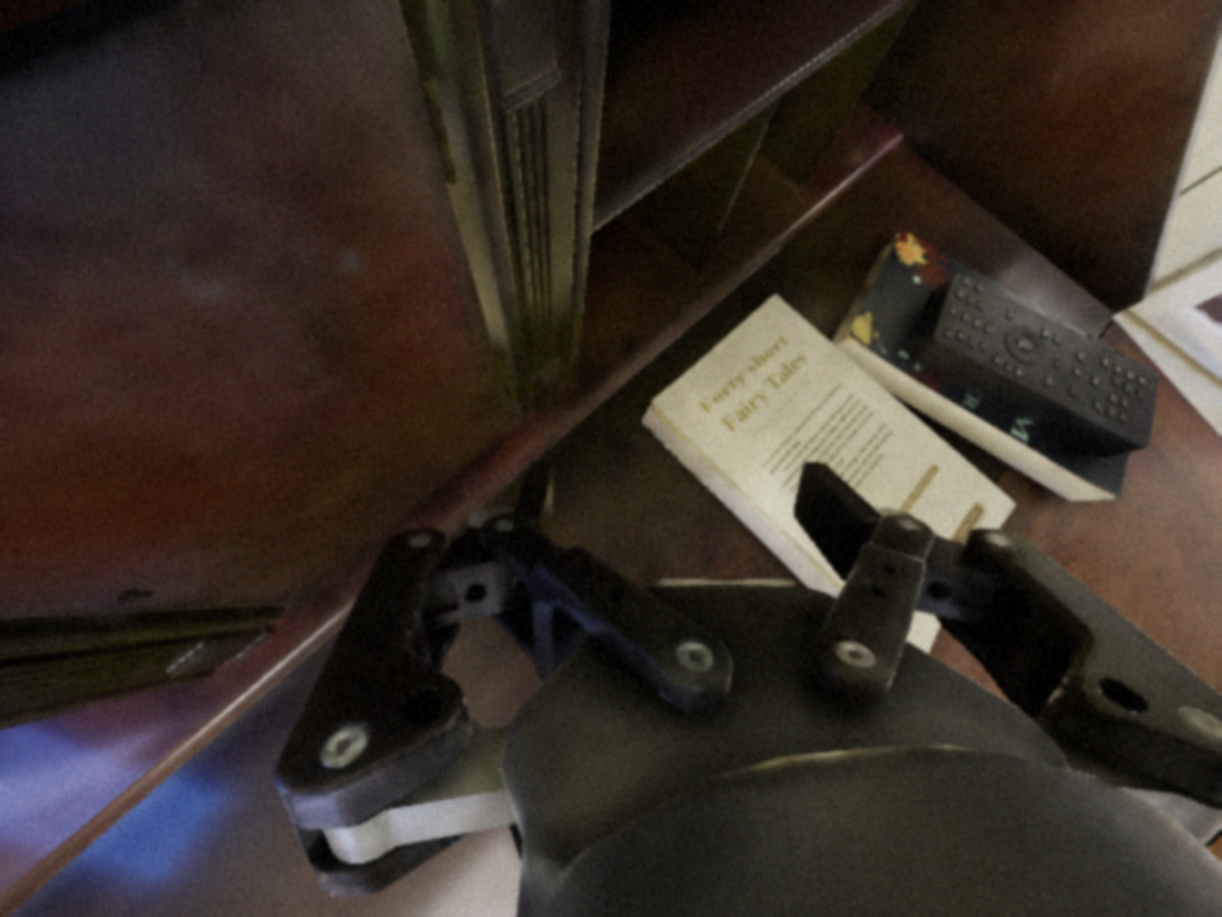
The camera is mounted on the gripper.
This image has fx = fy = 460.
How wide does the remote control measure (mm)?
Roughly 61 mm
